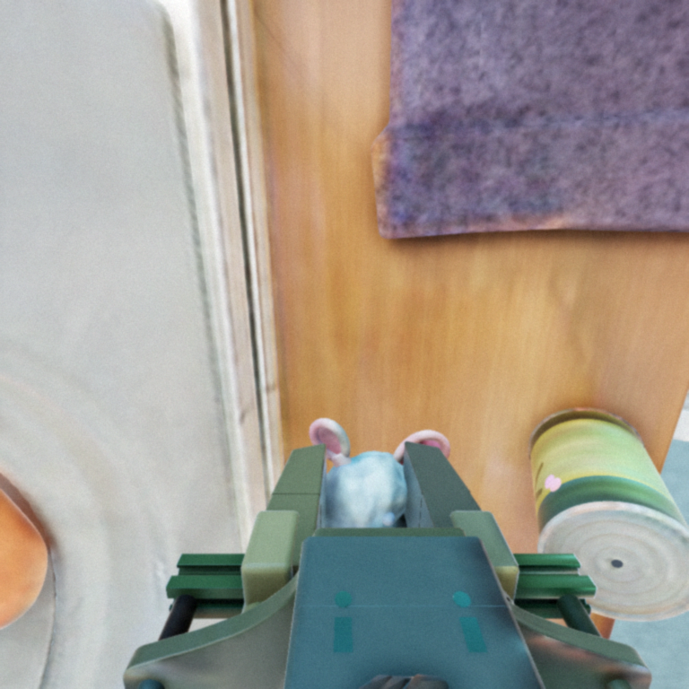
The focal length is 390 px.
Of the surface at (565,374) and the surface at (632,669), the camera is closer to the surface at (632,669).
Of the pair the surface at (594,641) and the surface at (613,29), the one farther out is the surface at (613,29).
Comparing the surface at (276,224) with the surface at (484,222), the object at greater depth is the surface at (276,224).
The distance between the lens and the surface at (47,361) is 104 mm.
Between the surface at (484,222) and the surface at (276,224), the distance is 92 mm.
